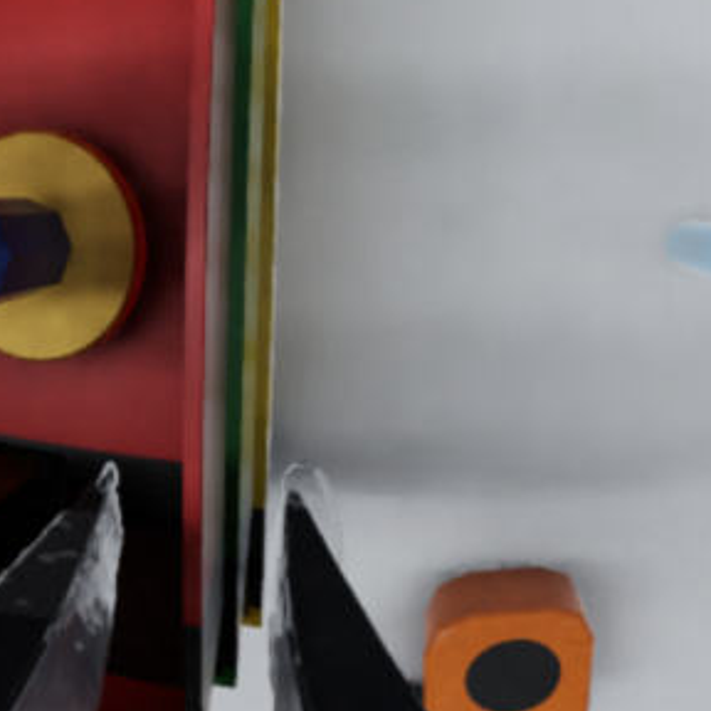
> What distance separates the yellow crate at [260, 453] from the camera?
approx. 0.146 meters
> How far back from the lens is pixel [188, 655]?
approx. 0.106 meters
> Which has the larger distance to the camera, pixel [344, 702] or the tape measure at [509, 672]?
the tape measure at [509, 672]
> distance from camera to pixel [38, 507]?
approx. 0.164 meters
